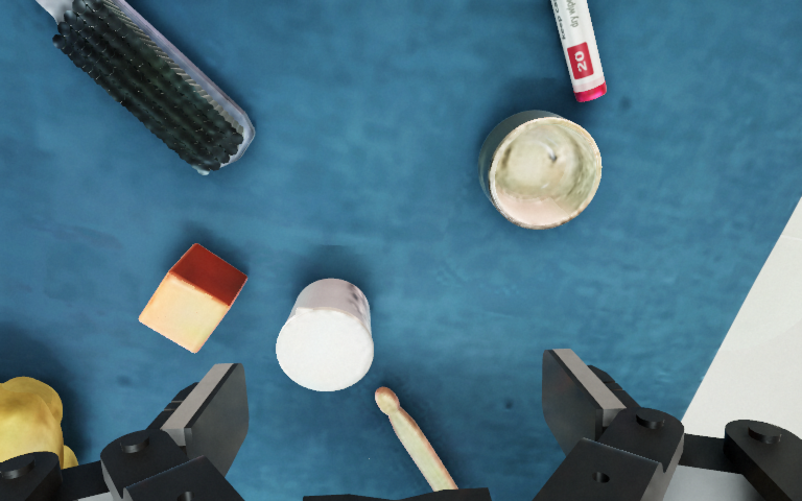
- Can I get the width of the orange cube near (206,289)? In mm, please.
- 38 millimetres
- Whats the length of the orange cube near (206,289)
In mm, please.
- 55 millimetres
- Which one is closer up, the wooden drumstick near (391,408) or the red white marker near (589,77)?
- The red white marker
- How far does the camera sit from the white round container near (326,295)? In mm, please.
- 289 millimetres
